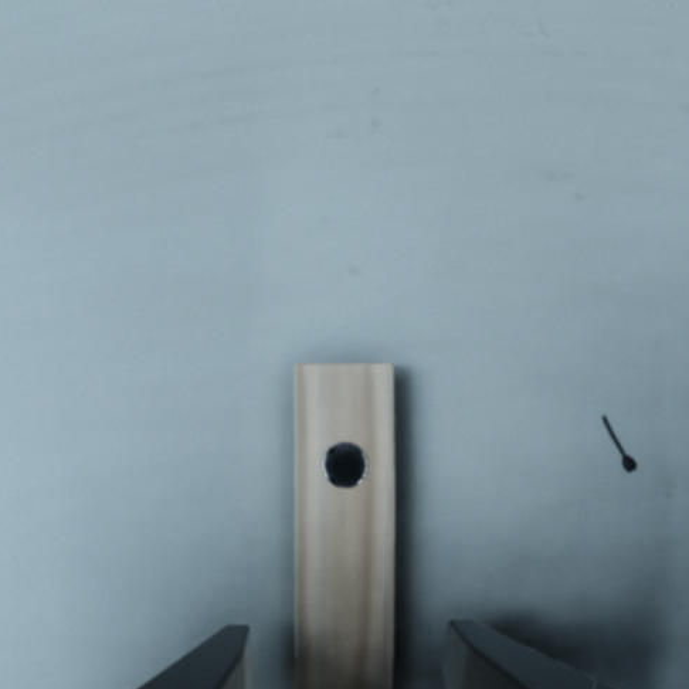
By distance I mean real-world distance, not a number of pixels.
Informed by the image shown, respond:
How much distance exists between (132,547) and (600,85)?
0.471 feet

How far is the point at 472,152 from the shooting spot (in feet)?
0.43

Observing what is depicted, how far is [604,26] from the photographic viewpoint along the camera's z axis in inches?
5.57

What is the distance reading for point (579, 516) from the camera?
11.8 centimetres

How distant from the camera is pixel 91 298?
4.74 inches

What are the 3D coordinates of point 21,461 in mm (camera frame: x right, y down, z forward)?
(-63, 21, 113)

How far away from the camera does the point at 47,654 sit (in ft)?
0.35

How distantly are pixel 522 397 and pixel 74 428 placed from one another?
0.09 meters

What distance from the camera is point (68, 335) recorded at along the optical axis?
119 millimetres

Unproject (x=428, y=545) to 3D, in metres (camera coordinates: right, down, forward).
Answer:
(0.016, 0.037, 0.115)

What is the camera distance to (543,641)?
11.3 centimetres

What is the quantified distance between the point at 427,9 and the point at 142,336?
3.89 inches

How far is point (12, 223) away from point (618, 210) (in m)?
0.13

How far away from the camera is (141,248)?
0.403 ft

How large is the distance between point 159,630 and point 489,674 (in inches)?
2.50

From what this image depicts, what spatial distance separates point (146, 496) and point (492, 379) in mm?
69

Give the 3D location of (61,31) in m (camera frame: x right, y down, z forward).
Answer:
(-0.065, -0.077, 0.133)

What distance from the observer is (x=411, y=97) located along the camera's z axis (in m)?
0.13
